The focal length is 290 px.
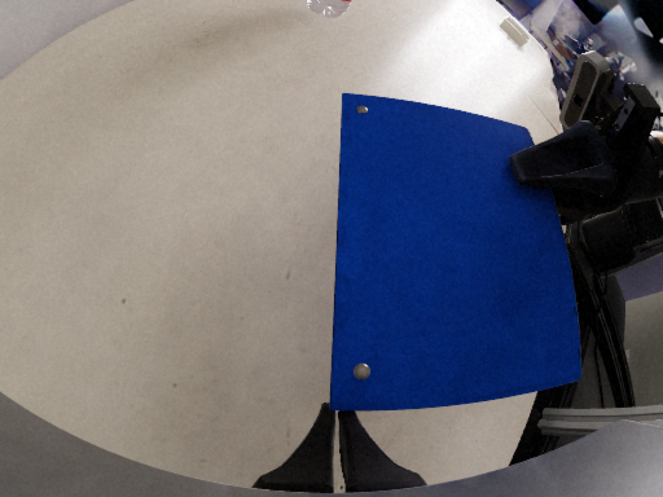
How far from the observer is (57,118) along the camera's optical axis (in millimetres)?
156

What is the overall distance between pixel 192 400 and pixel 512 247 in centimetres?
21.2

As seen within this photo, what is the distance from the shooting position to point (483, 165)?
0.544ft

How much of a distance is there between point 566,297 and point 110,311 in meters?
0.282

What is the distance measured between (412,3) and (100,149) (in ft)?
2.136

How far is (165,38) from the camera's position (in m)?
0.216

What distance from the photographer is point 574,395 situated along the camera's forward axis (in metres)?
0.330

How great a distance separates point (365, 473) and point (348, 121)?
178 mm

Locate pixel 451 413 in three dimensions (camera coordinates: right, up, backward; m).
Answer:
(0.106, -0.146, -0.217)

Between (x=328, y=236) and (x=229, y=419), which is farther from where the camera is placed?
(x=328, y=236)

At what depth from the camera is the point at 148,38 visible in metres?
0.209

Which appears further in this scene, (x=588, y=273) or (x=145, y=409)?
(x=588, y=273)

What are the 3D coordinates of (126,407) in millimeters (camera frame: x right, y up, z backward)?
(-128, -99, -133)

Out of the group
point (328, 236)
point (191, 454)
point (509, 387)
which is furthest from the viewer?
point (328, 236)

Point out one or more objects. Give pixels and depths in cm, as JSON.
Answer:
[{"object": "blue binder", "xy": [431, 243], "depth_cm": 14.4}]

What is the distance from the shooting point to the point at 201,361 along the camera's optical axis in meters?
0.162

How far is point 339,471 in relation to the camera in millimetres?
170

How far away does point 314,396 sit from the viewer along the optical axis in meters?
0.182
